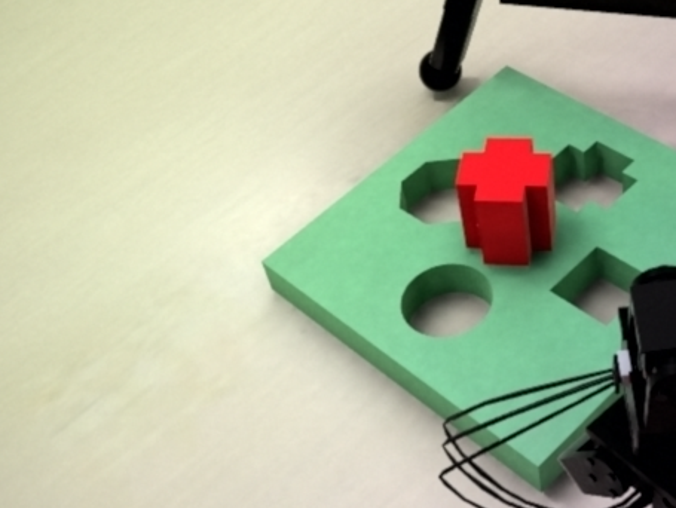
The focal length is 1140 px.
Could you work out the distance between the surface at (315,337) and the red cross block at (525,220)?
11.6 cm
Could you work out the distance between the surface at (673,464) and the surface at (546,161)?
19.0 cm
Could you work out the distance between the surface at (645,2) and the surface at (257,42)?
24.7 cm
